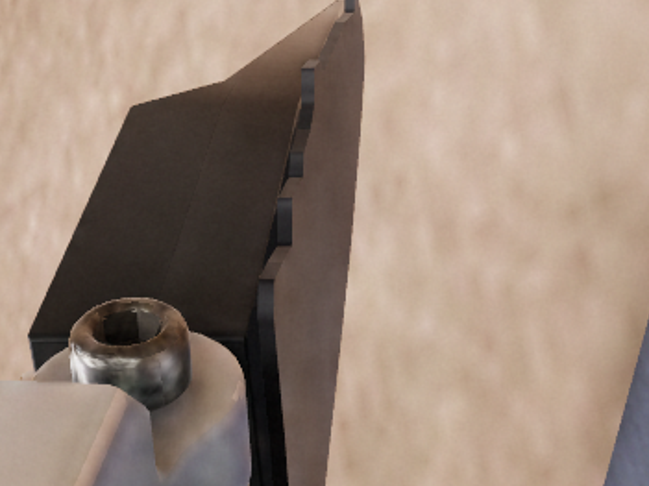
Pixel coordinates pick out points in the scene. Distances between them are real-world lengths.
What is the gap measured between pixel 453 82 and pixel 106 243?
0.253 metres

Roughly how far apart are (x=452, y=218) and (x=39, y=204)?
189mm

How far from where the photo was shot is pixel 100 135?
17.86 inches

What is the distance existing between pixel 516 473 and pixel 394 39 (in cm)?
10.1

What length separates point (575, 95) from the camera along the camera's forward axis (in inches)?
11.96

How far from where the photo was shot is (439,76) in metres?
0.336

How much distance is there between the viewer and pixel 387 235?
1.145 ft

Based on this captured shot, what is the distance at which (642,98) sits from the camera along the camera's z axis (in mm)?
290

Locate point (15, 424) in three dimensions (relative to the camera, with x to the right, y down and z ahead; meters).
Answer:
(-0.011, 0.006, 0.057)

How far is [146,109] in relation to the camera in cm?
9.9

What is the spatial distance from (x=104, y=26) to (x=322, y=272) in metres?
0.368

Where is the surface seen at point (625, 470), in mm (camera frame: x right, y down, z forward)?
(55, 41, 286)

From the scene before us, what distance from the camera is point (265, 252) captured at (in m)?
0.083

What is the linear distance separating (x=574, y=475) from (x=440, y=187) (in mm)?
69

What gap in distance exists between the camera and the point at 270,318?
7.7 centimetres

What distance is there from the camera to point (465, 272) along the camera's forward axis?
0.328 metres

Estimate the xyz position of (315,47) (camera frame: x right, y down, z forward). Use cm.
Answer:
(-0.1, -1.4, 11.3)

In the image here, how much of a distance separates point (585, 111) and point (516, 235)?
1.20 inches
